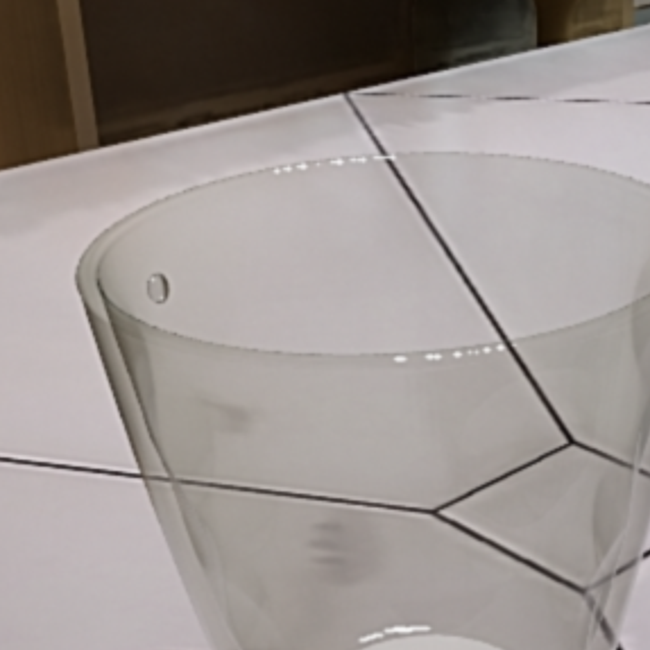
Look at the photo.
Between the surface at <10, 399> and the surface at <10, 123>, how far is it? 31.3 inches
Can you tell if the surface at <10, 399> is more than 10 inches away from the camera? yes
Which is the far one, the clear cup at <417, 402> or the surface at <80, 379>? the surface at <80, 379>
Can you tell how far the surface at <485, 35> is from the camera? 51.3 inches
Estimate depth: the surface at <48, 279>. 17.4 inches
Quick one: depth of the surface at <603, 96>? 24.5 inches
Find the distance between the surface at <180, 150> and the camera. 22.8 inches
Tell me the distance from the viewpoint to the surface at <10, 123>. 44.0 inches
